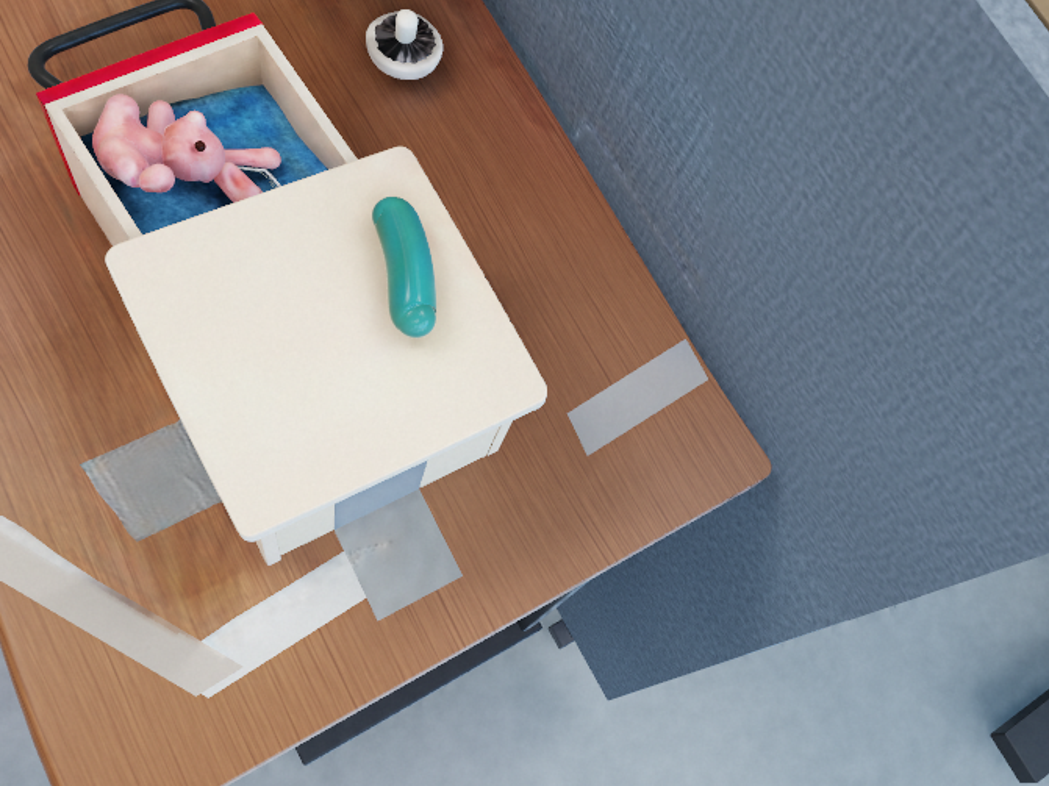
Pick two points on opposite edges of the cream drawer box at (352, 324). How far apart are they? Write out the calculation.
Actual size ≈ 15.2 cm
Endpoints: (176, 413), (476, 262)
Apparent size = √((476 - 176)² + (413 - 262)²) = 336 px
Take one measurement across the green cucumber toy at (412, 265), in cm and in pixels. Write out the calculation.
Actual size ≈ 2.1 cm
Endpoints: (386, 270), (432, 262)
Apparent size = √((432 - 386)² + (270 - 262)²) = 47 px
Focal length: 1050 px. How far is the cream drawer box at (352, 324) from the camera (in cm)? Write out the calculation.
Depth = focal length × actual size / apparent size = 1050 × 15.2 / 336 = 47.5 cm
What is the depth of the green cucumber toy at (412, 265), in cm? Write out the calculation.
Depth = focal length × actual size / apparent size = 1050 × 2.1 / 47 = 46.9 cm
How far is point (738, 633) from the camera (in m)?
0.775
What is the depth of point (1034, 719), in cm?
134.3
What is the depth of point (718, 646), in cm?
81.8
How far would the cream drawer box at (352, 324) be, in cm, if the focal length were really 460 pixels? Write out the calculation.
Depth = focal length × actual size / apparent size = 460 × 15.2 / 336 = 20.8 cm
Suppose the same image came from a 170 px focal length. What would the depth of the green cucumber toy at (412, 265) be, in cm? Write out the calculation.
Depth = focal length × actual size / apparent size = 170 × 2.1 / 47 = 7.6 cm
